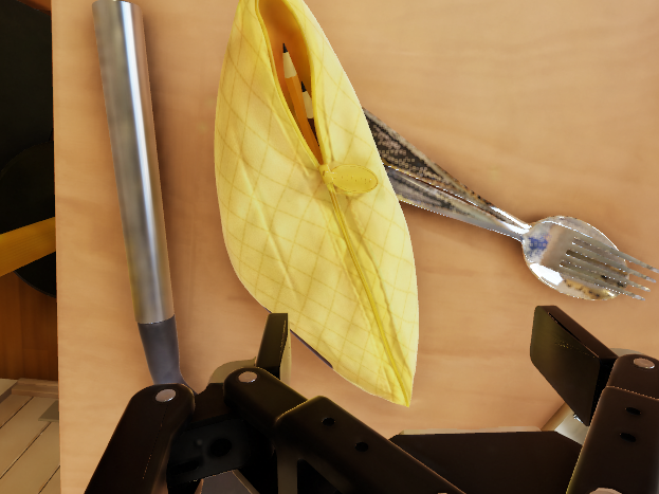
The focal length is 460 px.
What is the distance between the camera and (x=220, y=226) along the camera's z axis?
10.20 inches

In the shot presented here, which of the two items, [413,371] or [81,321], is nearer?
[413,371]

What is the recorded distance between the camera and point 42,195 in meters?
0.934

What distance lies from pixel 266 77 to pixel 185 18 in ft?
0.317

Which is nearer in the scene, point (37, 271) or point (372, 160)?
point (372, 160)

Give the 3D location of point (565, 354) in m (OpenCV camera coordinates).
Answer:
(0.070, 0.032, 0.136)

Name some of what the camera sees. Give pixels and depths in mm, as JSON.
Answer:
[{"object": "black spatula", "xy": [123, 61], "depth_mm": 214}, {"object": "spoon", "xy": [403, 159], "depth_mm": 248}, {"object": "silver fork", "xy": [541, 242], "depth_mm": 259}, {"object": "yellow pouch", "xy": [333, 216], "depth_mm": 205}]

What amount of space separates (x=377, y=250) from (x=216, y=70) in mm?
126

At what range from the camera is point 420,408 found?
294 millimetres

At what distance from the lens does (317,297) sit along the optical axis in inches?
8.62

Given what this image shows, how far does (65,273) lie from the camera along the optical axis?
0.263 metres

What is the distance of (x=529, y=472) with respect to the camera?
3.29 inches

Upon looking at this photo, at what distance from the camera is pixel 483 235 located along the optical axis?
0.872ft

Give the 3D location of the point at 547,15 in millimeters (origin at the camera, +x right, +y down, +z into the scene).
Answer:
(113, -120, 236)

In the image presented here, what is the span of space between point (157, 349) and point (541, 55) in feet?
0.842

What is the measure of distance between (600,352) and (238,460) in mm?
99

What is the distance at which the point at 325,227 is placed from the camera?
0.676ft
